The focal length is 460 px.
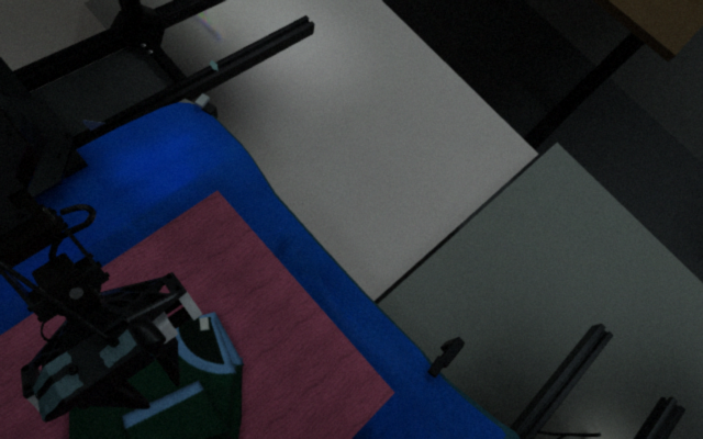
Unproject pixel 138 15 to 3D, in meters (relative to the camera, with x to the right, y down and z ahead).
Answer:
(-0.406, -0.389, 0.887)

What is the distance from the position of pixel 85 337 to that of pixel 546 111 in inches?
82.19

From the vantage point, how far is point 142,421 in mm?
570

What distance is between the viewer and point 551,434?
731 millimetres

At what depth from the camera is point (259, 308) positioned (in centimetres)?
68.1

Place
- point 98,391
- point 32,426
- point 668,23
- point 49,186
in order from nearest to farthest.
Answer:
point 98,391 → point 32,426 → point 49,186 → point 668,23

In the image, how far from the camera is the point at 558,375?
821mm

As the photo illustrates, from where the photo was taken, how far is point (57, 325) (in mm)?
623

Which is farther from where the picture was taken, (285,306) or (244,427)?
(285,306)

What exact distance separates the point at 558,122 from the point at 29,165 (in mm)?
2016

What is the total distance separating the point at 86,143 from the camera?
803mm

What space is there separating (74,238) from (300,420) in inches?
15.64

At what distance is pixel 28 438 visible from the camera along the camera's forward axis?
0.570m

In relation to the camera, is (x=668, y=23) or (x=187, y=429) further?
(x=668, y=23)

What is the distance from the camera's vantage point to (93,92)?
873 mm

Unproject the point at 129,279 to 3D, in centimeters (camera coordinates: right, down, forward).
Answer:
(-31.7, 8.5, 66.3)

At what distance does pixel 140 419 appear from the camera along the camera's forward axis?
0.571 metres

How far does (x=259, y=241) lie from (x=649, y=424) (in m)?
0.767

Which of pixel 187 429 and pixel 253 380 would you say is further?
pixel 253 380

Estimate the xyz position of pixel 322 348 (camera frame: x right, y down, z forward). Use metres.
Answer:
(-0.042, 0.188, 0.676)

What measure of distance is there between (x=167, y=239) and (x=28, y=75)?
43.9 centimetres

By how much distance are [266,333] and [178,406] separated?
14.6 cm

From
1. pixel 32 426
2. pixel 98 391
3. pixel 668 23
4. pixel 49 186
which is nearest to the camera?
pixel 98 391
